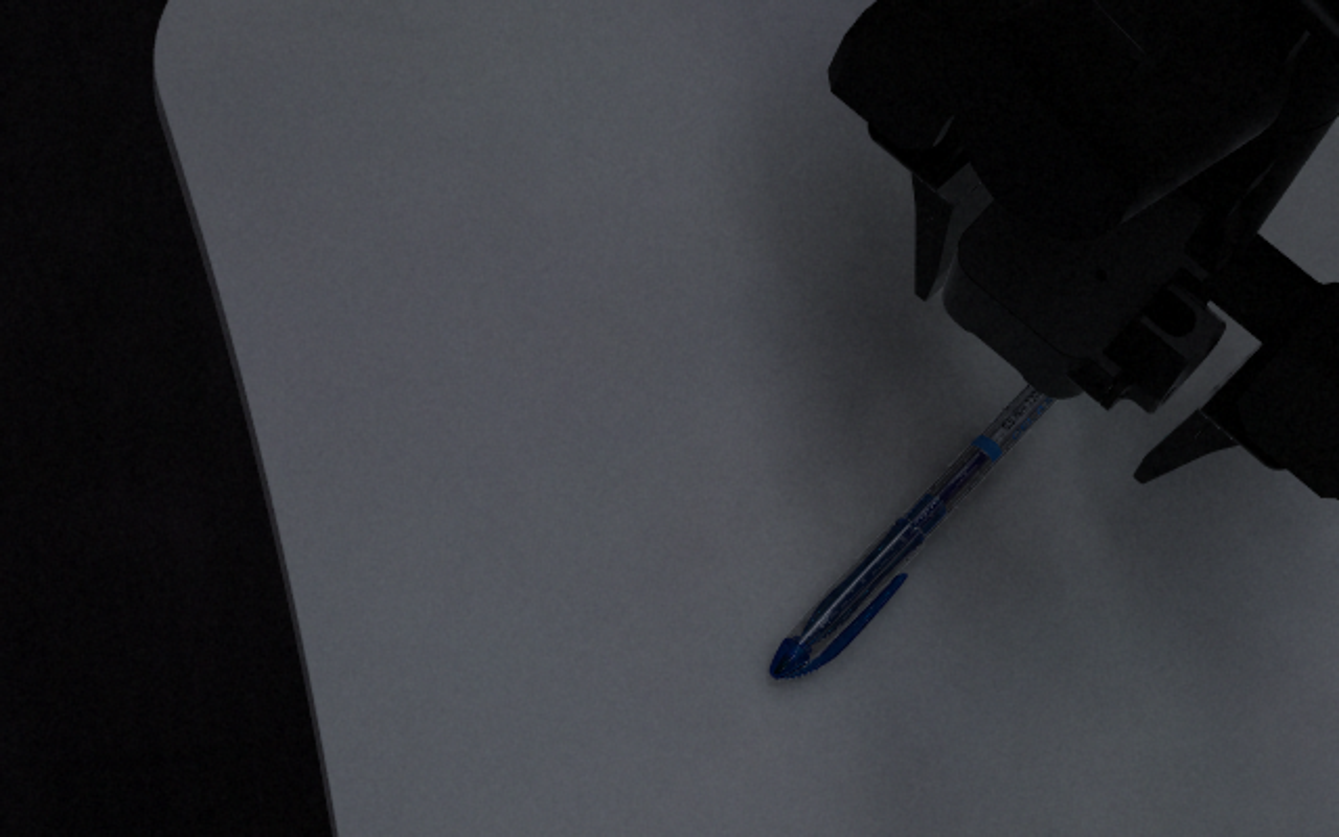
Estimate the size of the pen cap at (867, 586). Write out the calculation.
True size ≈ 6.3 cm
Endpoints: (781, 679), (920, 530)
Apparent size = √((920 - 781)² + (679 - 530)²) = 204 px
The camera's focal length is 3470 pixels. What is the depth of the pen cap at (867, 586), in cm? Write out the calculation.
Depth = focal length · true size / apparent size = 3470 · 6.3 / 204 = 107.2 cm
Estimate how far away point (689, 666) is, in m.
1.020
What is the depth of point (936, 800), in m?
1.013
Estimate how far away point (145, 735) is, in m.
1.679
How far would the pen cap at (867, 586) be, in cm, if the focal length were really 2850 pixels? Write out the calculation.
Depth = focal length · true size / apparent size = 2850 · 6.3 / 204 = 88.0 cm
